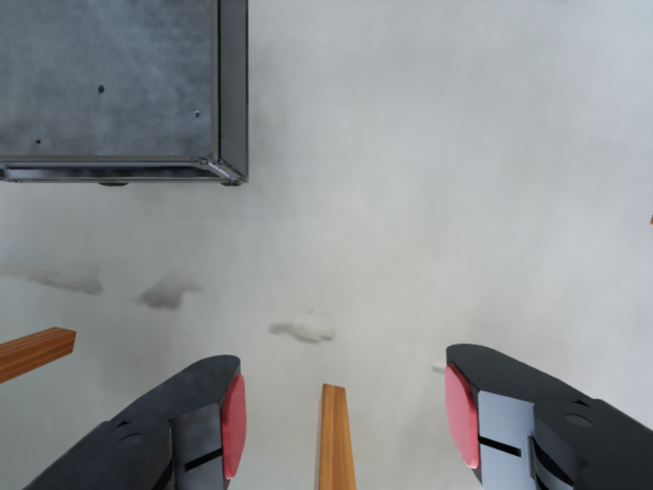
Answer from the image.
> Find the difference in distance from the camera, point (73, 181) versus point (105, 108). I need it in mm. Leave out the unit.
174
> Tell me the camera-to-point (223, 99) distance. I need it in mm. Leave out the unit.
428
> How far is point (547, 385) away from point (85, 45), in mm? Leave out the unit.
627
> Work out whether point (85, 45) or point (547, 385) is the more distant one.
point (85, 45)
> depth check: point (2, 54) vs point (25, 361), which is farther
point (25, 361)
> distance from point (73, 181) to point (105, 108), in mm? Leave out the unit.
281
